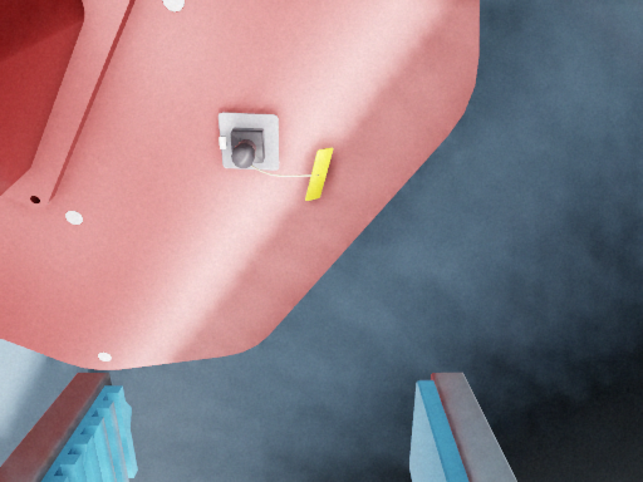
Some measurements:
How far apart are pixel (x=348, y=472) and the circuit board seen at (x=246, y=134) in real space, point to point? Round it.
~109 cm
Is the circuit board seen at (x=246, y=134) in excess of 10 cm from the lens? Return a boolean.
True
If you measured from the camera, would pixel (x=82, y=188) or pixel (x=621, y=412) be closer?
Pixel (x=82, y=188)
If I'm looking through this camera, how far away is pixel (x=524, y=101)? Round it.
~63 cm
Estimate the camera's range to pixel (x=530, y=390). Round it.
~99 cm
